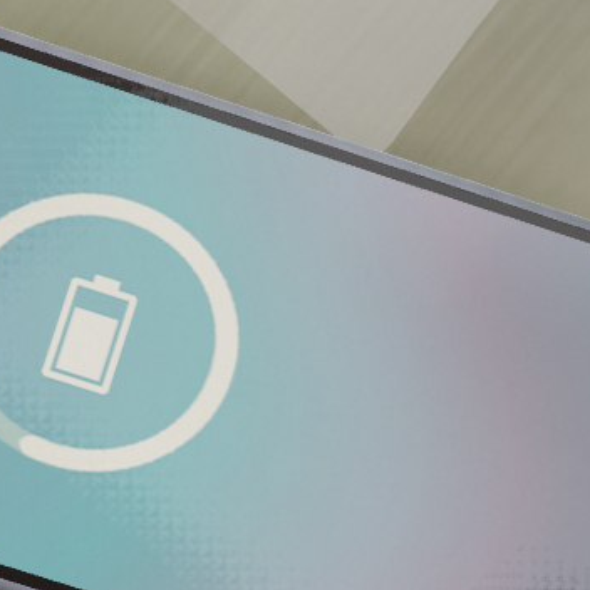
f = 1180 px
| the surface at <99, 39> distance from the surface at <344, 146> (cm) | 6.7 |
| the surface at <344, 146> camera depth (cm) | 16.4 |
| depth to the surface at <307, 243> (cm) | 16.1 |
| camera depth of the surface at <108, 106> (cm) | 15.9 |
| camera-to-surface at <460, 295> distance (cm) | 16.4 |
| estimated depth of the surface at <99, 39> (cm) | 21.0 |
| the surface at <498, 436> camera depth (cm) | 16.3 |
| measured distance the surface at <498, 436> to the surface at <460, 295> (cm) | 2.0 |
